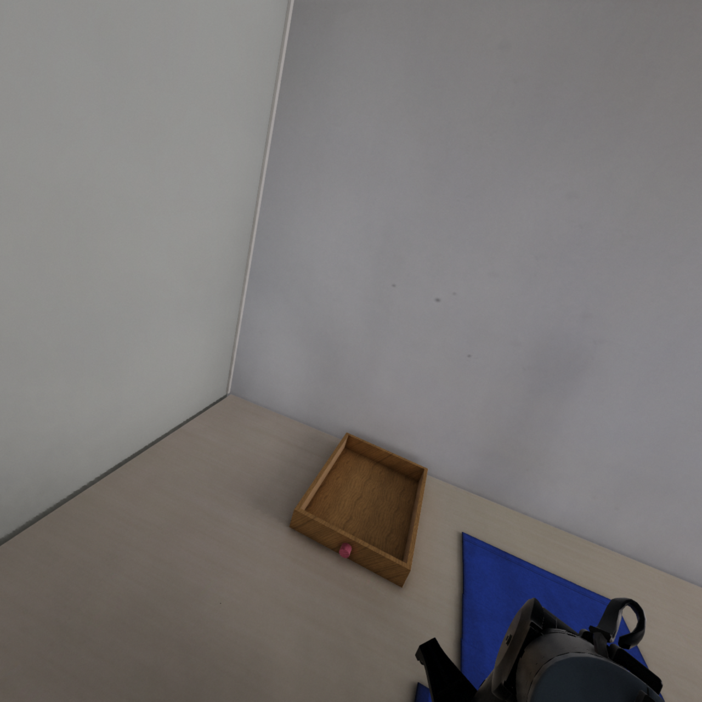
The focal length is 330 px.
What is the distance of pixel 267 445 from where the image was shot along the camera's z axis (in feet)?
2.496

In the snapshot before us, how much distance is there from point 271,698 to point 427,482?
0.509 meters

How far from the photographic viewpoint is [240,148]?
24.86 inches

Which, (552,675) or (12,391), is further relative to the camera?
(12,391)

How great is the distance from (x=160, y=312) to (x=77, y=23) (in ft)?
1.210

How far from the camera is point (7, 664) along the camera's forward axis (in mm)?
341

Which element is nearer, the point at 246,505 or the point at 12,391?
the point at 12,391

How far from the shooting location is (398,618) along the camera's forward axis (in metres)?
0.488

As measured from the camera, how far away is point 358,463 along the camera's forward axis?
2.570 feet

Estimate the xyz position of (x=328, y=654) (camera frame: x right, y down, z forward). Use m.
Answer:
(-0.030, 0.396, 0.424)

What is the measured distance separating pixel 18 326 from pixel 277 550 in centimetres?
47.2

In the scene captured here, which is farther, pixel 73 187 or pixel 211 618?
pixel 211 618

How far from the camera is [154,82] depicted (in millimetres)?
434

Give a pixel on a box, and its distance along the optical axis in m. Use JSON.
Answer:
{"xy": [386, 490], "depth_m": 0.725}

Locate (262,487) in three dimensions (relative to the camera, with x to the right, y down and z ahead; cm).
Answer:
(-17.5, 27.0, 64.4)

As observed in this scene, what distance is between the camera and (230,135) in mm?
595

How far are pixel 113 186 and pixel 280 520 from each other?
576 millimetres

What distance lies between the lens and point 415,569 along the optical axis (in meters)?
0.570
